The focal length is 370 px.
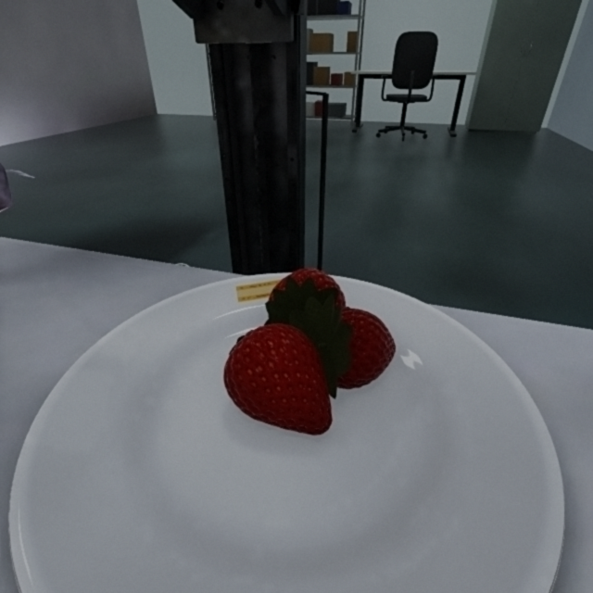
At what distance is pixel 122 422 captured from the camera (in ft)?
0.38

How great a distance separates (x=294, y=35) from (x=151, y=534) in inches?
22.99

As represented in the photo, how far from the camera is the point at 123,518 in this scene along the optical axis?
0.09 m

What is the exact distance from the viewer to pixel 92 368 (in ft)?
0.43

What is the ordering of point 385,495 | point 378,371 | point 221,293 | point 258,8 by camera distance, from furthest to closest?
point 258,8 > point 221,293 > point 378,371 > point 385,495

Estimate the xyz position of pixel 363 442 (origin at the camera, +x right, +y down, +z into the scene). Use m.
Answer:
(0.021, 0.046, 0.116)

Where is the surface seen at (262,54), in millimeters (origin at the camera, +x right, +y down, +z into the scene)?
(-51, -365, 558)

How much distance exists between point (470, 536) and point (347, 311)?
0.07 meters

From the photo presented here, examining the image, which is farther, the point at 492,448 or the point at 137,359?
the point at 137,359

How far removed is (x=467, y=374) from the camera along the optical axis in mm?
131

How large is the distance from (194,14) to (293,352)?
0.54m

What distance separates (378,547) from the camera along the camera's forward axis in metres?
0.09

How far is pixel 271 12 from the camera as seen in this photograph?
471 mm

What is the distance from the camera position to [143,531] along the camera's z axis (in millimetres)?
89

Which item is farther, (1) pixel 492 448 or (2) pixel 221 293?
(2) pixel 221 293

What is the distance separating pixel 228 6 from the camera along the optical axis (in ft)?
1.58

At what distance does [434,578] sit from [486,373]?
2.79 inches
